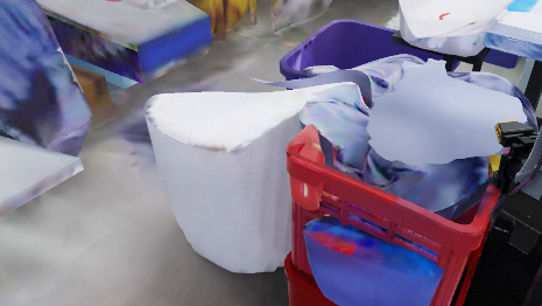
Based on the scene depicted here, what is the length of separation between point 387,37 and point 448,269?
108.5cm

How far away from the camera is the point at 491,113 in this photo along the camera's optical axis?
38.61 inches

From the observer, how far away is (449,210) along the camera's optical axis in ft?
3.19

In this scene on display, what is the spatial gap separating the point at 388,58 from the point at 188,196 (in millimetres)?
659

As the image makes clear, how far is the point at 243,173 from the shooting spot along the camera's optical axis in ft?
3.93

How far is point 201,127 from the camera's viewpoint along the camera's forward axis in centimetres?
124.0

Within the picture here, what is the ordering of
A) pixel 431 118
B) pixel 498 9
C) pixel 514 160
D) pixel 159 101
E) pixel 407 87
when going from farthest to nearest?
pixel 159 101 > pixel 498 9 > pixel 407 87 > pixel 431 118 > pixel 514 160

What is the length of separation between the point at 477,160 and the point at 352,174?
0.931 ft

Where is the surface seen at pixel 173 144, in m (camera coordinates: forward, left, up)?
(1.271, 0.243, 0.022)

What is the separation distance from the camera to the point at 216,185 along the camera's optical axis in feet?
4.11

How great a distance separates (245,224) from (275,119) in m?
0.33

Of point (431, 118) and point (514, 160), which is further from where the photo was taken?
point (431, 118)

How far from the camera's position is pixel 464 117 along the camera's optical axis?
3.190ft

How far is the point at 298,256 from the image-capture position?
3.543 ft

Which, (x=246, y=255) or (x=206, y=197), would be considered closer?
(x=206, y=197)

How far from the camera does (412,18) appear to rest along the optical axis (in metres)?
1.26

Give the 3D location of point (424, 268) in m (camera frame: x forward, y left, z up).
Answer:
(0.833, -0.270, -0.201)
